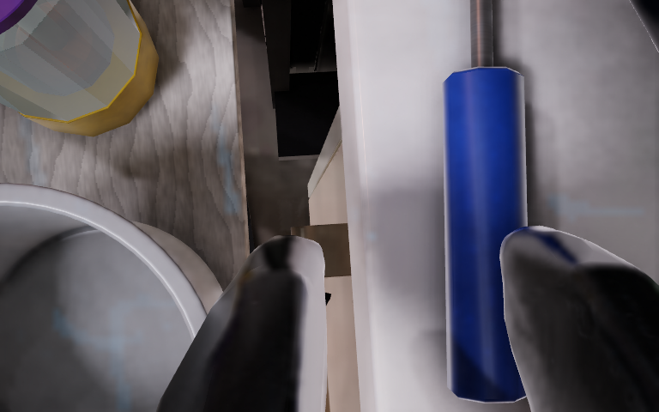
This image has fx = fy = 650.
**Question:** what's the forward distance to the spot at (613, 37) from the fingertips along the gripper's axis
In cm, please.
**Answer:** around 5.3 cm

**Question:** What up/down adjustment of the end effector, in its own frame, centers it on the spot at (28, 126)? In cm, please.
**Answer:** 2.5 cm down

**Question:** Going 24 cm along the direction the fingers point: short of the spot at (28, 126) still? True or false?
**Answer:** false

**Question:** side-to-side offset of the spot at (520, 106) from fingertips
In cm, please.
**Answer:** 2.5 cm right

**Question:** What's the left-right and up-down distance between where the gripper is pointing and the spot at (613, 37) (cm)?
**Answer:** 5.0 cm right / 2.0 cm up

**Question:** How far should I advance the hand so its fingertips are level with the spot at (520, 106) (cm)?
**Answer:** around 3.2 cm

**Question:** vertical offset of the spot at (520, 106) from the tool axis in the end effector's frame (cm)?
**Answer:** 1.3 cm up

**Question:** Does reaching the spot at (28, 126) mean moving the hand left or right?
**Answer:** left

